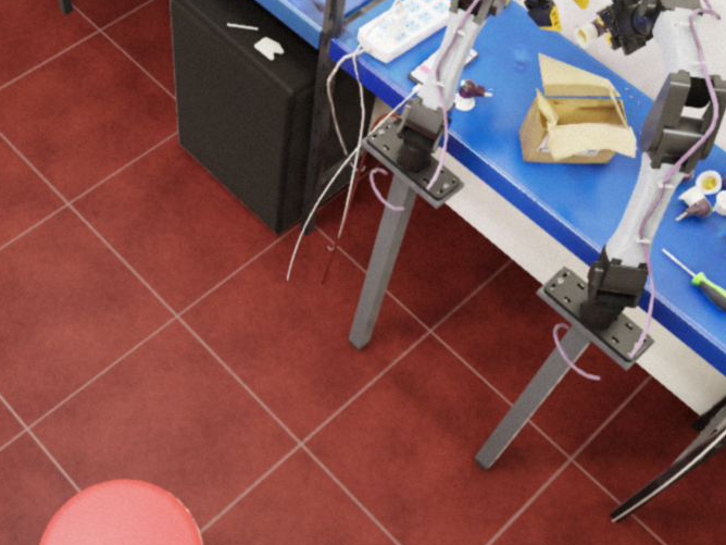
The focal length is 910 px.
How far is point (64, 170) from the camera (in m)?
2.735
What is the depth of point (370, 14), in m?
2.023
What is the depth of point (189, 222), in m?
2.666
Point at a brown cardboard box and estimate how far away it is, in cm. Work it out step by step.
Pixel: (574, 140)
Endpoints: (577, 68), (577, 163)
Size in pixels = 163 - 68 = 95 px
Physical size: about 18.8 cm
Distance from the camera = focal length * physical size / size in pixels = 910 * 18.8 / 95 = 180.1 cm
